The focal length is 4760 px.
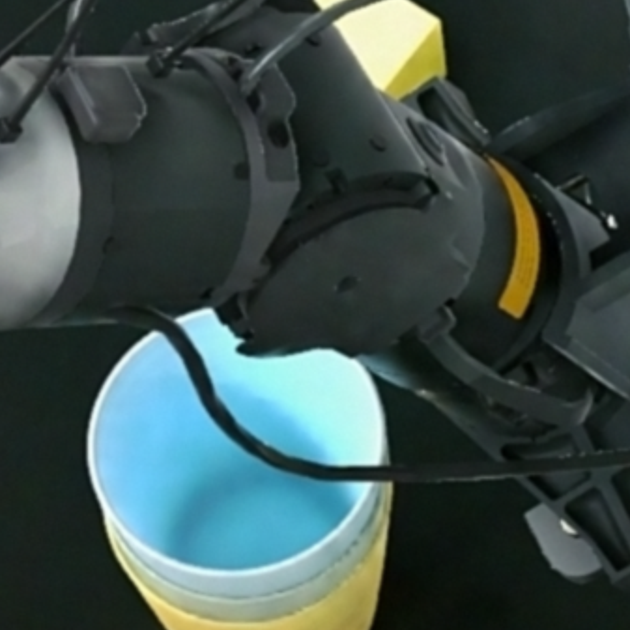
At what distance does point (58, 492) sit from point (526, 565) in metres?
0.13

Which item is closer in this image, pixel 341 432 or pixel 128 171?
pixel 128 171

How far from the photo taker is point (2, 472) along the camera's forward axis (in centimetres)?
134.9

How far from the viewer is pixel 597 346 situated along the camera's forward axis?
1.14m

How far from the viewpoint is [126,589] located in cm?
133.1

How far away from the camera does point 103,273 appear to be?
99.2cm

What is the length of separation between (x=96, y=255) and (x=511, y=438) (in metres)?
0.22

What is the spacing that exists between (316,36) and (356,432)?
0.734ft

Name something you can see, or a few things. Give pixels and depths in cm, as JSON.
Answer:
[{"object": "green cup", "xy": [227, 610], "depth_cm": 122.6}]

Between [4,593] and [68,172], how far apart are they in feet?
1.22

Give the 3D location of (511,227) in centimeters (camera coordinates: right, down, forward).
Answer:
(4.6, -2.0, 111.0)

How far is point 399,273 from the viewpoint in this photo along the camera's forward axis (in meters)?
1.05

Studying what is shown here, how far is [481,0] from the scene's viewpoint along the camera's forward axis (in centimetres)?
140.1

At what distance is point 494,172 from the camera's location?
44.05 inches

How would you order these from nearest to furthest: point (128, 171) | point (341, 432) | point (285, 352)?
point (128, 171)
point (285, 352)
point (341, 432)

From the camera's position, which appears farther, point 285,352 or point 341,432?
point 341,432

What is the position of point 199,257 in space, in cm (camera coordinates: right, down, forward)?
(-2.5, -1.2, 100.8)

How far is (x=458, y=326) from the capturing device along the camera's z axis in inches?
43.40
